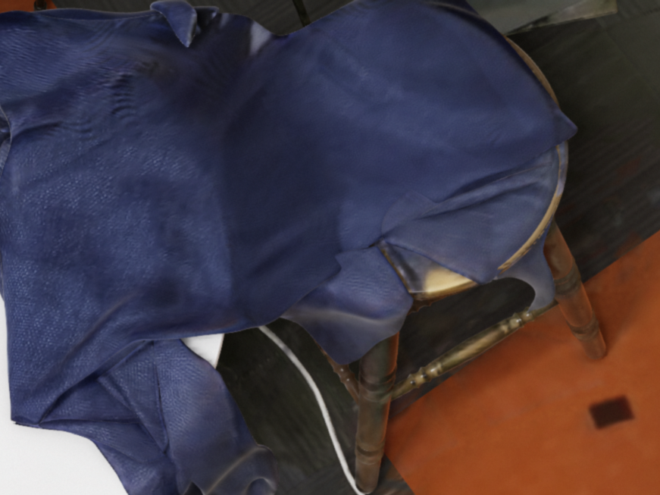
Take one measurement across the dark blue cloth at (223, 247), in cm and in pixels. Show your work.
Physical size ≈ 63.5 cm
Edges: (3, 301), (559, 165)
Apparent size = √((559 - 3)² + (301 - 165)²) = 572 px
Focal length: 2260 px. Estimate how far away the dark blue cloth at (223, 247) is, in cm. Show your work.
Distance = focal length · physical size / apparent size = 2260 · 63.5 / 572 = 250.9 cm
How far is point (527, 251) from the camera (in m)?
2.501
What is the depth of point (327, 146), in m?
2.502
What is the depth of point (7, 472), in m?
2.290
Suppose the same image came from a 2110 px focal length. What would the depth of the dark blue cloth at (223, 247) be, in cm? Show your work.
Distance = focal length · physical size / apparent size = 2110 · 63.5 / 572 = 234.2 cm
